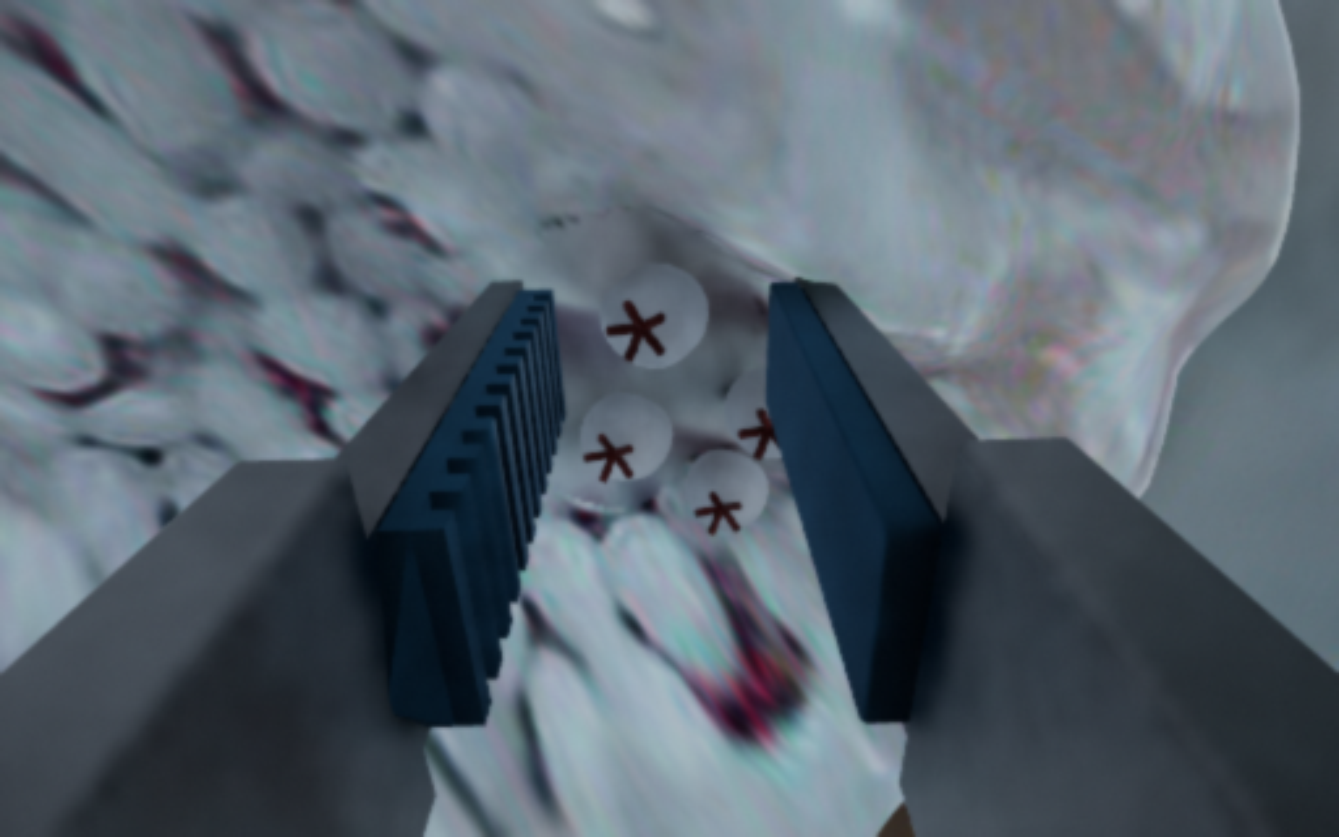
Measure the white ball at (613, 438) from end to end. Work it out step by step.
Physical size ≈ 1.4 cm
Edges: (580, 438), (672, 438)
Apparent size = 672 − 580 = 92 px
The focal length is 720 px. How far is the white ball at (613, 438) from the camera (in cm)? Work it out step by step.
Depth = focal length × physical size ÷ apparent size = 720 × 1.4 ÷ 92 = 11.0 cm
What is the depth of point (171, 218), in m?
0.097
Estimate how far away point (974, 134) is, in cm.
7.8
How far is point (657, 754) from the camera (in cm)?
11.3
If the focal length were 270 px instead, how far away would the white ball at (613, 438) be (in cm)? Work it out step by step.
Depth = focal length × physical size ÷ apparent size = 270 × 1.4 ÷ 92 = 4.1 cm
